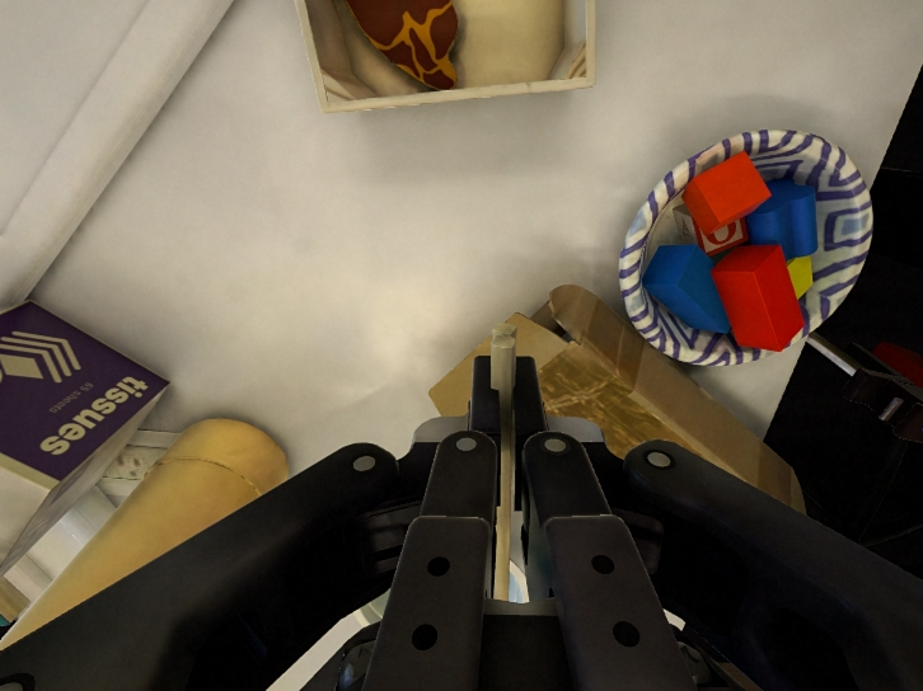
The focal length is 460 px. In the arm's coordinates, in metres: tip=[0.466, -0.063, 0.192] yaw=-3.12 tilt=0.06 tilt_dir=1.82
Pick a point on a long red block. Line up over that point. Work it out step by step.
Long red block: pixel (754, 294)
Where the gripper would land: (490, 225)
Error right in the image ≈ 0.153 m
Error up in the image ≈ -0.027 m
Image right, in the arm's axes = (cos(yaw), sin(yaw)) = (cos(-3.12), sin(-3.12)) = (-1.000, -0.022)
Image up, in the arm's axes = (-sin(yaw), cos(yaw)) = (0.022, -1.000)
Move = error right · image right + error up · image up = 0.153 · (-1.000, -0.022) + (-0.027) · (0.022, -1.000) = (-0.154, 0.024) m
New position = tip + move = (0.466, -0.063) + (-0.154, 0.024) = (0.312, -0.039) m
Distance to move = √((-0.154)² + 0.024²) = 0.156 m
Lined up before the move (within 0.02 m)? 0.156 ≥ 0.02, so no
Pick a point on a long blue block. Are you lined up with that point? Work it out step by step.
Long blue block: pixel (702, 302)
Where the gripper would land: (490, 225)
Error right in the image ≈ 0.131 m
Error up in the image ≈ -0.038 m
Image right, in the arm's axes = (cos(yaw), sin(yaw)) = (cos(-3.12), sin(-3.12)) = (-1.000, -0.022)
Image up, in the arm's axes = (-sin(yaw), cos(yaw)) = (0.022, -1.000)
Move = error right · image right + error up · image up = 0.131 · (-1.000, -0.022) + (-0.038) · (0.022, -1.000) = (-0.132, 0.035) m
New position = tip + move = (0.466, -0.063) + (-0.132, 0.035) = (0.334, -0.028) m
Distance to move = √((-0.132)² + 0.035²) = 0.137 m
Lined up (within 0.02 m)? 0.137 ≥ 0.02, so no
